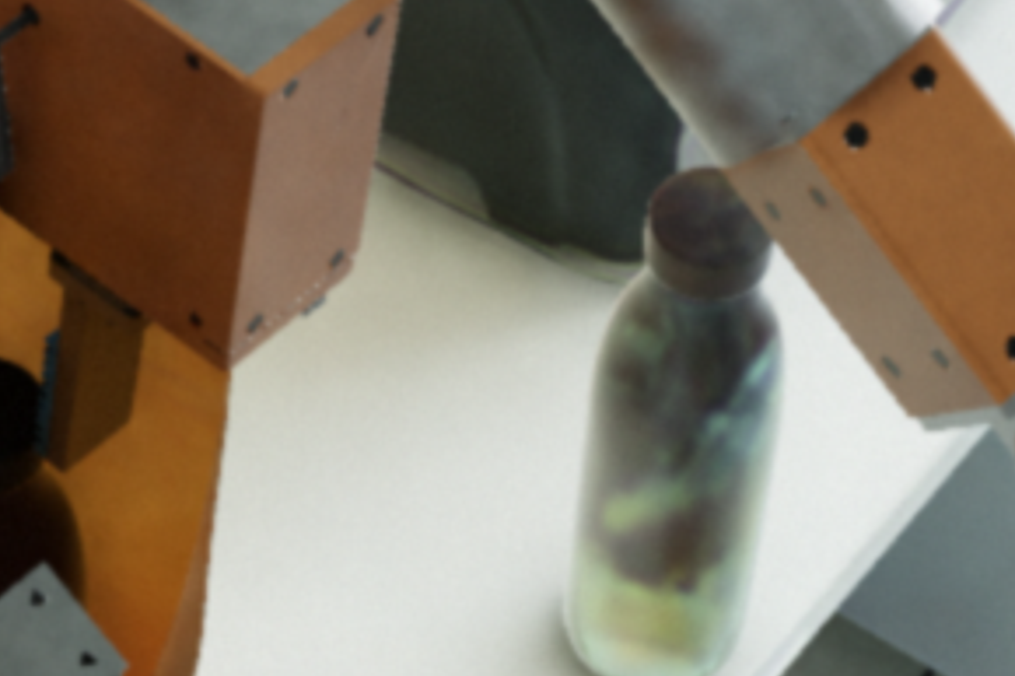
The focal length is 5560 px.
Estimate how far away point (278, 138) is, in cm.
114.2
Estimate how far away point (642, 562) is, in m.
1.438
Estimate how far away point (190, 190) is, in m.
1.162
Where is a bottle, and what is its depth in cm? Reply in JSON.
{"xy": [673, 534], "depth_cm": 142.5}
